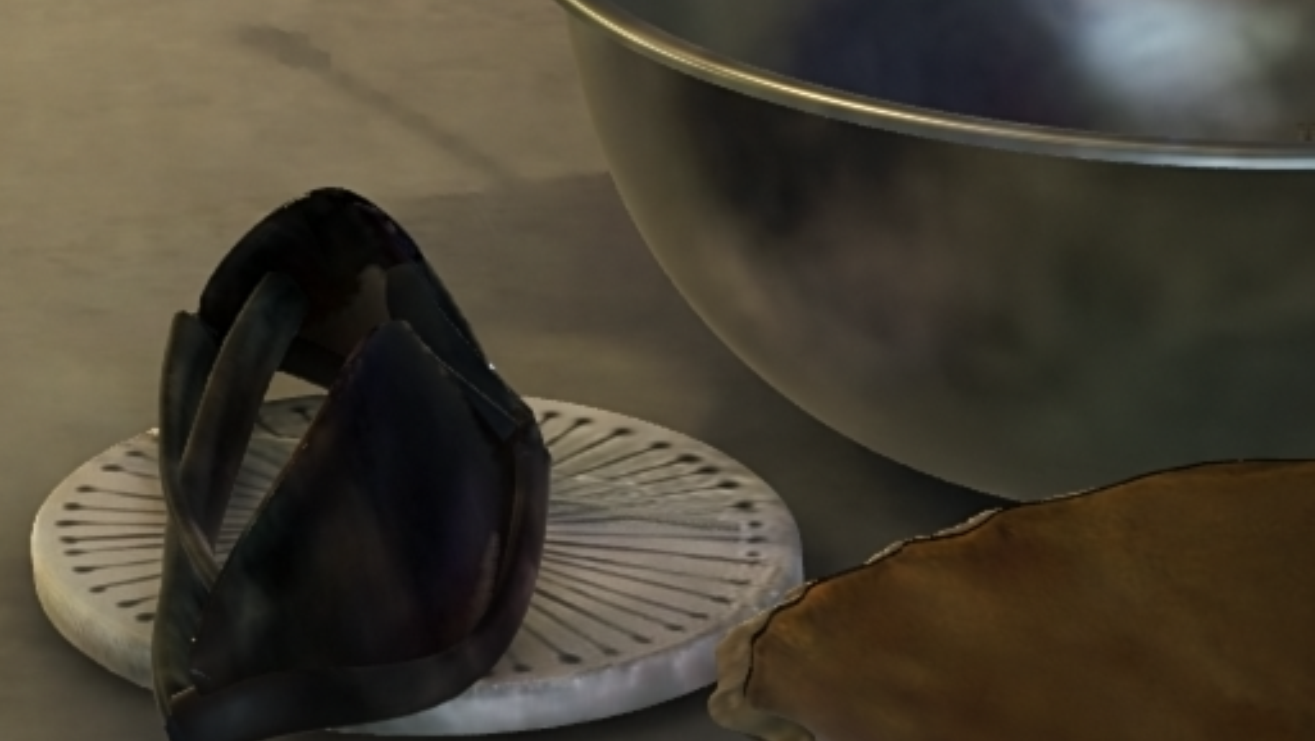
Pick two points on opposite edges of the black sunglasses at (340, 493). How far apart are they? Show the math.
Actual size ≈ 5.4 cm
Opposite edges: (162, 488), (548, 500)
Apparent size = √((548 - 162)² + (500 - 488)²) = 386 px
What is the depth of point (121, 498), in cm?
95.3
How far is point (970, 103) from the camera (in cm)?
106.5
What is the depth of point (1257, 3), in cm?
107.0
